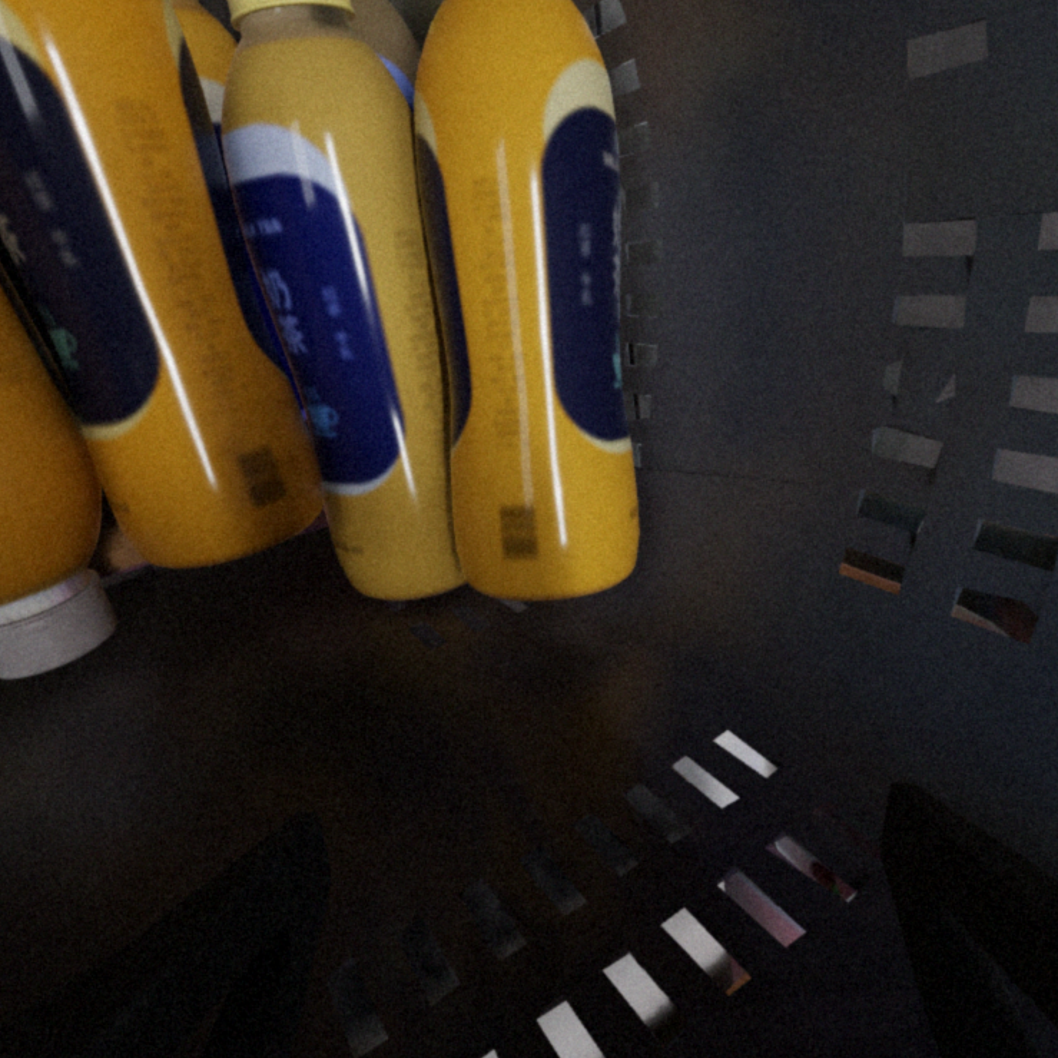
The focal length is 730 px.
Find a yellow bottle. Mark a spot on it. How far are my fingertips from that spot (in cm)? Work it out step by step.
Where the fingertips would meet: pixel (601, 829), depth ≈ 10.9 cm
Yellow bottle: pixel (550, 335), depth ≈ 23.2 cm
Ahead = object depth - fingertip depth = 23.2 - 10.9 = 12.3 cm
Right of the fingertips ≈ -1.3 cm
Down from the fingertips ≈ -10.2 cm
Total distance = √(ahead² + right² + down²) = √(12.3² + (-1.3)² + (-10.2)²) = 16.0 cm
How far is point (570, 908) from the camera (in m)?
0.207
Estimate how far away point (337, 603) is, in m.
0.299
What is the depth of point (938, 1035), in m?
0.092
